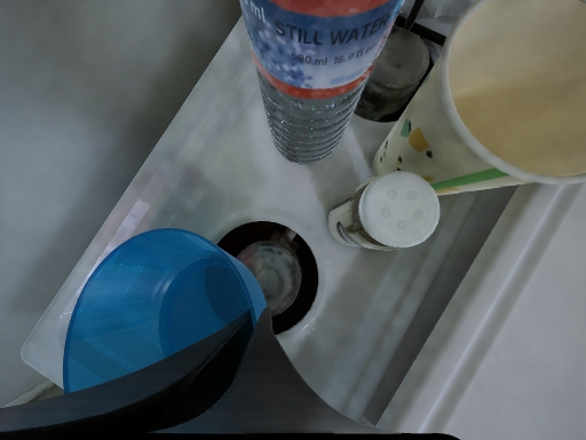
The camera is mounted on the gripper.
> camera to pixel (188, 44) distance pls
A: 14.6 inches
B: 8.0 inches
B
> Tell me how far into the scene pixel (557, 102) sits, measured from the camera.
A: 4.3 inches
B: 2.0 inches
A
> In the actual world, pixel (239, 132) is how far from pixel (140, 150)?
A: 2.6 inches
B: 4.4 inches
B
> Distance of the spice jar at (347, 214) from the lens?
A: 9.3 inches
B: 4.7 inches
B
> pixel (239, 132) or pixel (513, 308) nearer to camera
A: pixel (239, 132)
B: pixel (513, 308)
B
